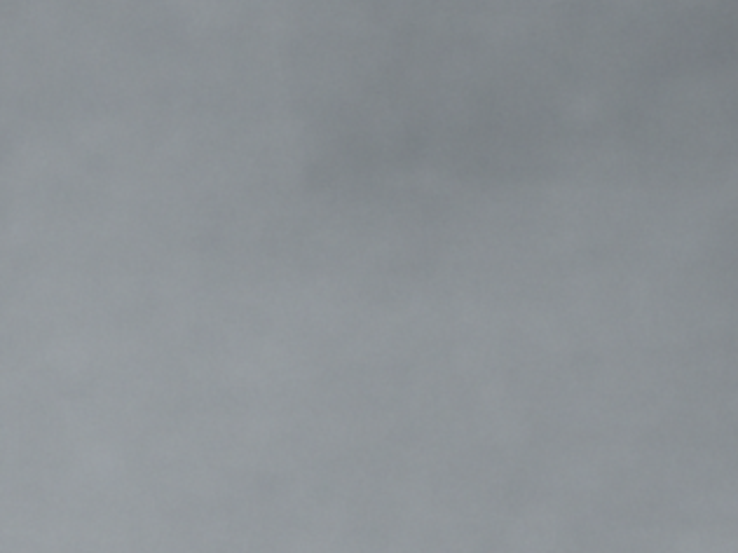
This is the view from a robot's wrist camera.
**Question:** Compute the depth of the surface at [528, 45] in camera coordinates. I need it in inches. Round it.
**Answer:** 6

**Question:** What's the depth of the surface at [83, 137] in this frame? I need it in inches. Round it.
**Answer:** 6

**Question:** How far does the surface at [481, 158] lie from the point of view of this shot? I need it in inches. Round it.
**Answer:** 6

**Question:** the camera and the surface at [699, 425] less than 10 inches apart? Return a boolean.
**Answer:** true

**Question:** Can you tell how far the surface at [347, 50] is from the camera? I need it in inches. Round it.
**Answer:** 6

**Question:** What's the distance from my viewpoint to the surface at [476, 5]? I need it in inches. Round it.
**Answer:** 6

